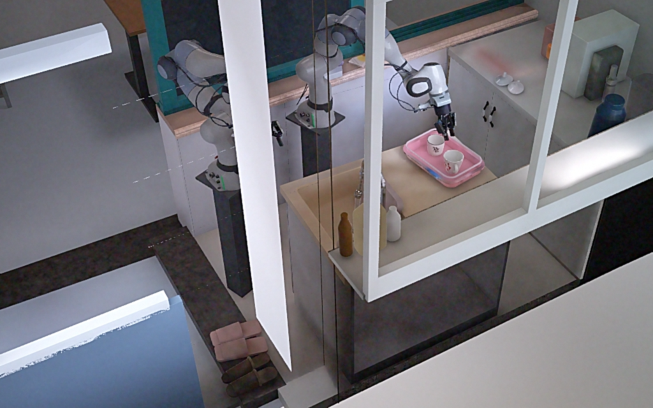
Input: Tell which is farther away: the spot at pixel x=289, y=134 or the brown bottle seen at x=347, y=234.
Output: That's the spot at pixel x=289, y=134.
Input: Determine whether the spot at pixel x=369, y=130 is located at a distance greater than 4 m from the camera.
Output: No.
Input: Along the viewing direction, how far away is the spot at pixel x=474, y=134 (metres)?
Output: It's 4.66 m away.
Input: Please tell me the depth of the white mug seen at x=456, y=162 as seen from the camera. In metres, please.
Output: It's 3.65 m away.
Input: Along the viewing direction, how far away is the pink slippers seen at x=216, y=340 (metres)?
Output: 3.96 m or so.
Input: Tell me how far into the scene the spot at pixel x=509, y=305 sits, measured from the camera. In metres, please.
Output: It's 4.11 m away.
